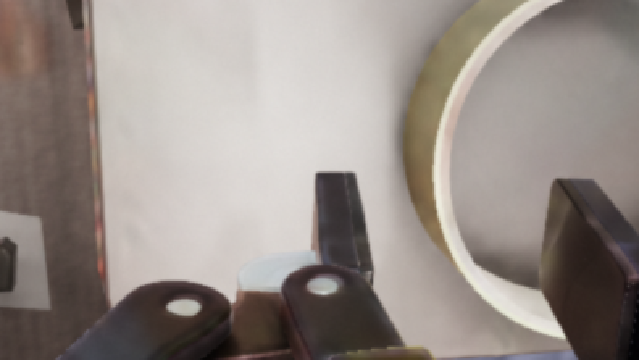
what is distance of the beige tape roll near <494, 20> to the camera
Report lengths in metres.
I'd estimate 0.202 m.

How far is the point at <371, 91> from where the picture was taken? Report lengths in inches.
About 8.8 in.

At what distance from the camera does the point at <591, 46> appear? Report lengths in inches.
The point at <591, 46> sits about 9.2 in away.

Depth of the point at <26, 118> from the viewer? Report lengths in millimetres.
Depth: 1025 mm.

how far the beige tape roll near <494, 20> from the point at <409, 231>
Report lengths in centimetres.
Roughly 5.7 cm in a straight line.

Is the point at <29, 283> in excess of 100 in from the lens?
nope

